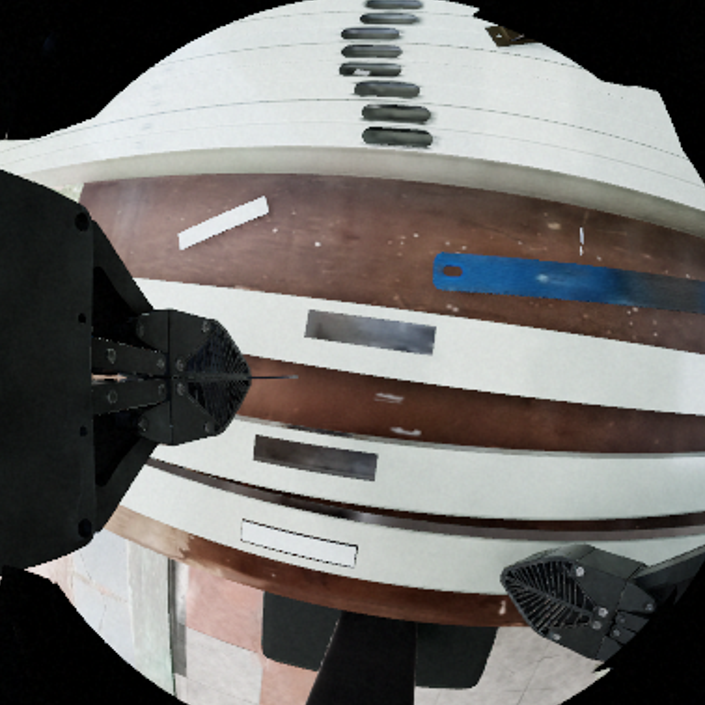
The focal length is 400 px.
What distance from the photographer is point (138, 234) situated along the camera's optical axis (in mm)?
285

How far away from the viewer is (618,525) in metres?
0.216

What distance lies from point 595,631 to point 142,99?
1.512ft

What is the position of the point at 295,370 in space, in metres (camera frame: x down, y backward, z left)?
(0.012, -0.257, 0.037)

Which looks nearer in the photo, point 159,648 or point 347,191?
point 347,191

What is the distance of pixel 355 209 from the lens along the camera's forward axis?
0.842 ft

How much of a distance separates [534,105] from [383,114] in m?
0.102

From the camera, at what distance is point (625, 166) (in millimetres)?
189

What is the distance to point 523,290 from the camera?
0.769 ft

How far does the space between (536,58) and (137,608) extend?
5.712ft

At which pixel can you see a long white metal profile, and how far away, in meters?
(515, 155), 0.201 meters

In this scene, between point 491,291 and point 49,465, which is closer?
point 49,465

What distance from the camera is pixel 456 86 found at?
20.9cm

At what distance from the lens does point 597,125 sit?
193 millimetres

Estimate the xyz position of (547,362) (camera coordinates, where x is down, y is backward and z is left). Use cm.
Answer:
(0.7, -21.4, -11.4)

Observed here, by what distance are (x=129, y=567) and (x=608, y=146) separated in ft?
5.283

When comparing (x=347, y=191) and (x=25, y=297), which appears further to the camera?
(x=347, y=191)

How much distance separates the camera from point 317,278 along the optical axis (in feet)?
0.847
